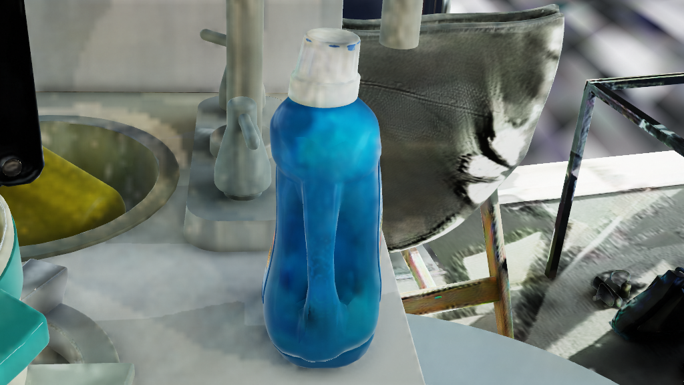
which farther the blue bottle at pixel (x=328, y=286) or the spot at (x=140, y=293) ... spot at (x=140, y=293)
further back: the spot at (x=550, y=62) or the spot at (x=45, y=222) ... spot at (x=550, y=62)
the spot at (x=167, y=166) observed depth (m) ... 0.457
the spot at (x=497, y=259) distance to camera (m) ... 2.101
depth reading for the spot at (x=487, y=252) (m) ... 2.146
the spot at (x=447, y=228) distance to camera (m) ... 2.037
